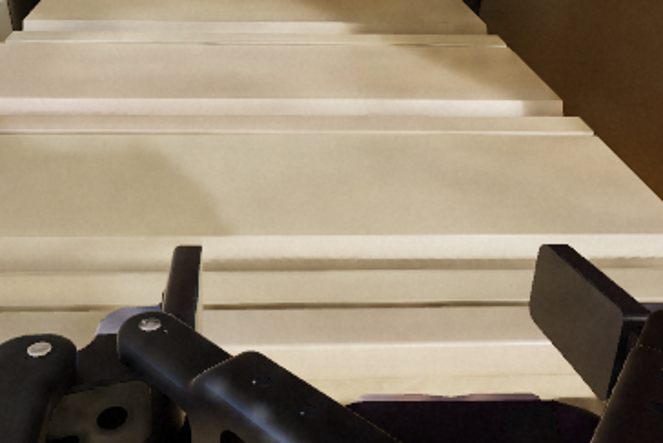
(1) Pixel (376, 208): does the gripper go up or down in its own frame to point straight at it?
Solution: down
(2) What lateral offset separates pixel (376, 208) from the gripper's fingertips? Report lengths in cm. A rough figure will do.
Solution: 3 centimetres to the right
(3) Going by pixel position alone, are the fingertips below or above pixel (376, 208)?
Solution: below
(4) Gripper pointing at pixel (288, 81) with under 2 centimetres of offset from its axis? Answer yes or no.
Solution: yes
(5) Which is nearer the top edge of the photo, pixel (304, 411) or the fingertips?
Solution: the fingertips
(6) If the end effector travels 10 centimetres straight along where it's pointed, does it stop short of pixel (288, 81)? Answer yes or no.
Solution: yes
